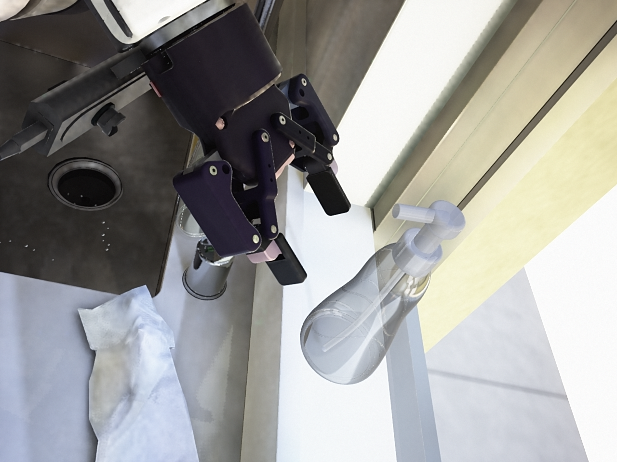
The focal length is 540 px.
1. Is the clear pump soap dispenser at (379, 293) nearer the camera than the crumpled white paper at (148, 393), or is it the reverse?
the clear pump soap dispenser
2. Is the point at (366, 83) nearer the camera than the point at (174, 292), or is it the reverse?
the point at (366, 83)
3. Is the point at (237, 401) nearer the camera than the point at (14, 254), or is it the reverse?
the point at (237, 401)
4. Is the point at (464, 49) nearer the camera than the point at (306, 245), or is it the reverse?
the point at (464, 49)
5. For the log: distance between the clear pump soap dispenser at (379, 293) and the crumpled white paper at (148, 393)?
about 22.3cm
